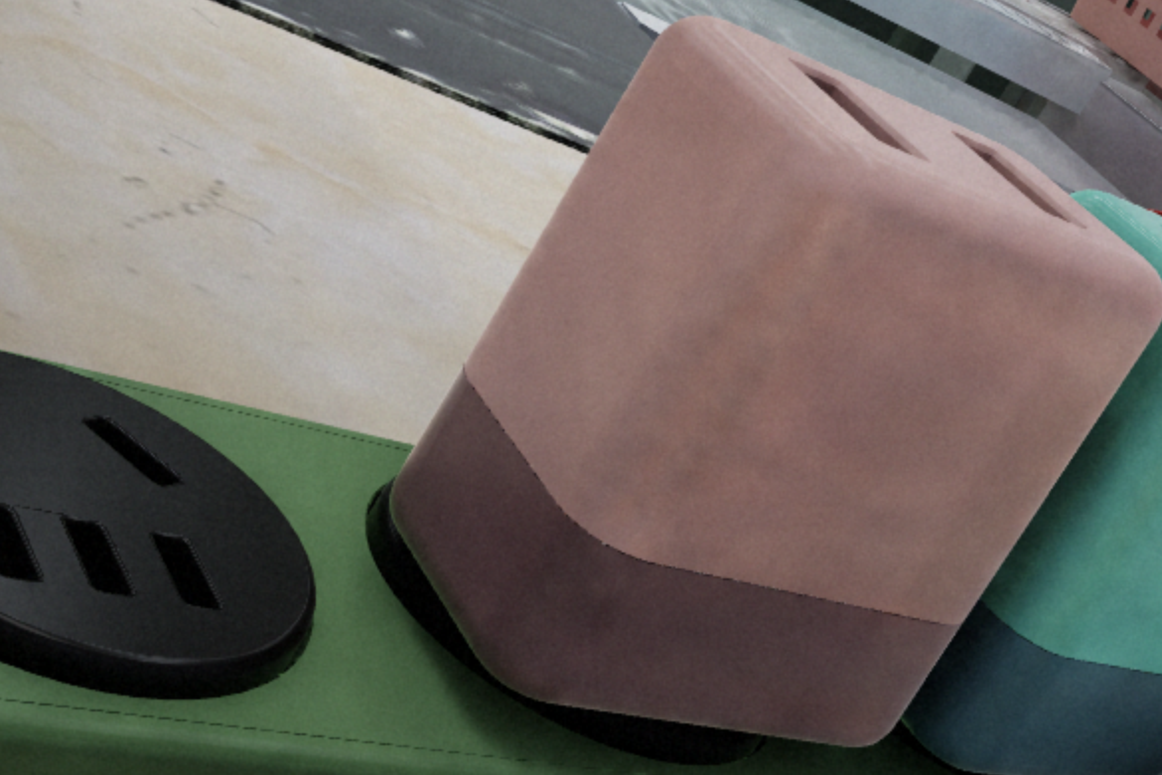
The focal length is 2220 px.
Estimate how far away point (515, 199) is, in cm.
37.7
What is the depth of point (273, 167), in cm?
32.4
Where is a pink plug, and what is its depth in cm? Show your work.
Location: (692, 487)
Endpoints: (595, 709), (944, 119)
Apparent size = √((944 - 595)² + (709 - 119)²) = 685 px
True size ≈ 5.0 cm
Distance from the camera = focal length × true size / apparent size = 2220 × 5.0 / 685 = 16.2 cm
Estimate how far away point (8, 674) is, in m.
0.131
